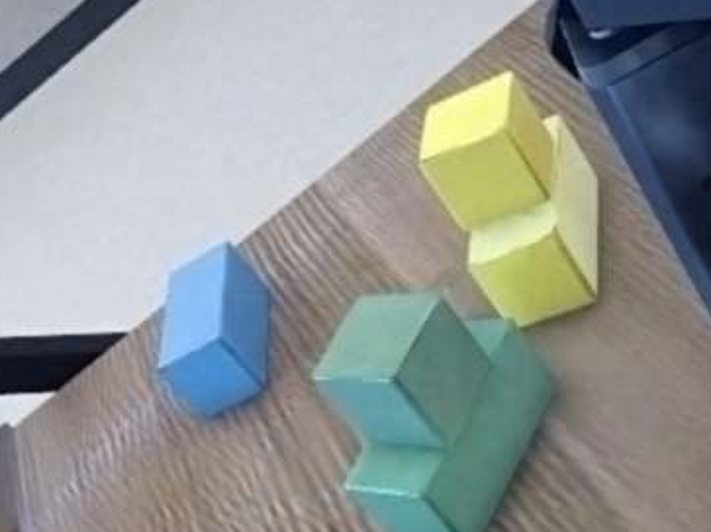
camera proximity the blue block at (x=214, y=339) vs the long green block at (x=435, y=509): The long green block.
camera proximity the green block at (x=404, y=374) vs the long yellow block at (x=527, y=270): The green block.
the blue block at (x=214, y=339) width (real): 4.0 cm.
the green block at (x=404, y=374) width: 4.1 cm.
